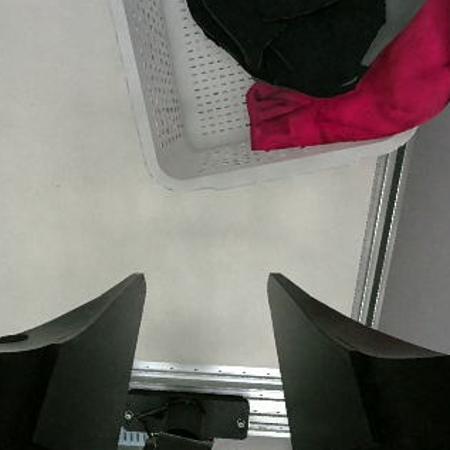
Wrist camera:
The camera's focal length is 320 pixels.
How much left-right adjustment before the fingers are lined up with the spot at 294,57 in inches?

right by 3.2 in

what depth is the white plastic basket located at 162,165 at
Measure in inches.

12.6 in

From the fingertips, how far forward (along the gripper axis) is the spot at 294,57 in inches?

10.3 in

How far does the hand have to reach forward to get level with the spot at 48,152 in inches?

11.3 in

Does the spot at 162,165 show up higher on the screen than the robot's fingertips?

yes

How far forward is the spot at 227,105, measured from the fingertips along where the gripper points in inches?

12.3 in

